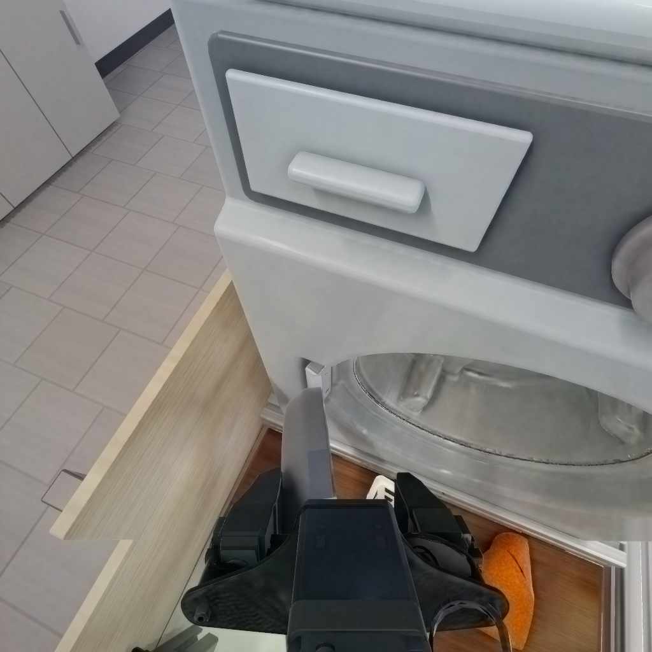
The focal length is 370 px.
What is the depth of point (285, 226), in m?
0.180
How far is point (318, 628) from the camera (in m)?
0.073
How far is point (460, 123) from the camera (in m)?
0.109
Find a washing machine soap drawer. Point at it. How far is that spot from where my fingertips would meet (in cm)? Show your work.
Where the fingertips would meet: pixel (337, 484), depth ≈ 18.1 cm
Washing machine soap drawer: pixel (442, 201), depth ≈ 13.3 cm
Forward = object depth − fingertip depth = 13.3 − 18.1 = -4.8 cm
Right of the fingertips ≈ 3.6 cm
Down from the fingertips ≈ -12.2 cm
Distance = √(forward² + right² + down²) = √((-4.8)² + 3.6² + (-12.2)²) = 13.6 cm
